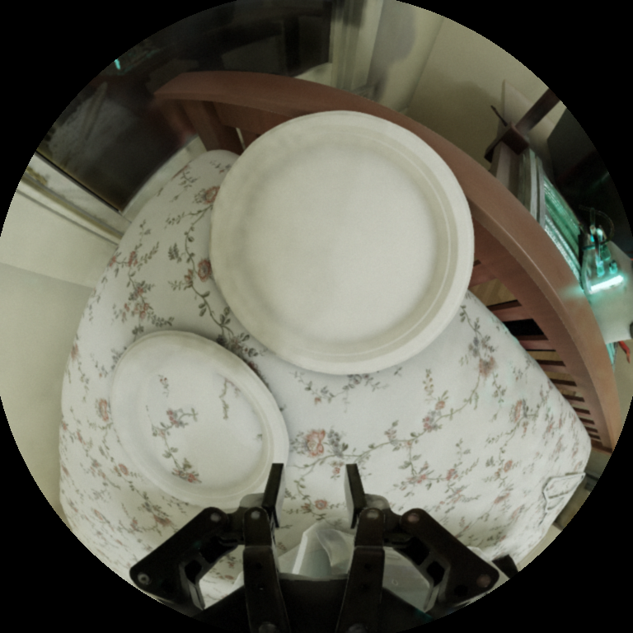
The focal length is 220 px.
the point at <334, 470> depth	0.23 m
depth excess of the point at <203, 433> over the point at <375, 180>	0.06 m
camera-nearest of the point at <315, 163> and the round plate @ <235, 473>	the point at <315, 163>
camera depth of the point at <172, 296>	0.23 m
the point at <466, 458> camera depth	0.23 m
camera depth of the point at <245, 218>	0.21 m
